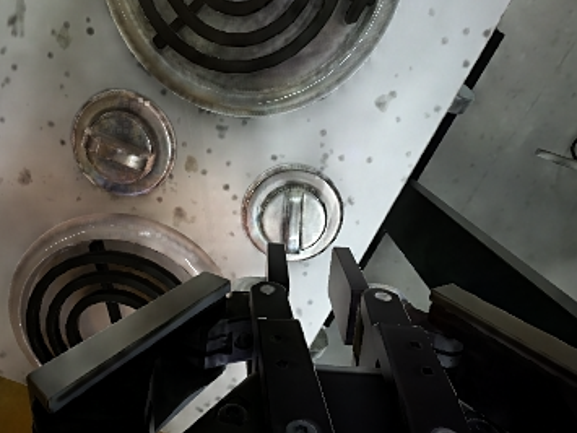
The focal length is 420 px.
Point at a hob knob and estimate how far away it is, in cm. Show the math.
Position in the image: (122, 157)
Edges: (104, 114), (137, 180)
Span in pixels = √((137 - 104)² + (180 - 114)²) = 74 px
True span ≈ 3.5 cm
Distance = focal length × true span / span in pixels = 420 × 3.5 / 74 = 19.9 cm
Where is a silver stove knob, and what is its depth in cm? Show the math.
Position in the image: (281, 209)
Edges: (269, 193), (316, 240)
Span in pixels = √((316 - 269)² + (240 - 193)²) = 66 px
True span ≈ 3.5 cm
Distance = focal length × true span / span in pixels = 420 × 3.5 / 66 = 22.3 cm
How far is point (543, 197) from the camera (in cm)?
79.3
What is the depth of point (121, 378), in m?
0.090
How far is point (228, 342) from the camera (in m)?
0.123
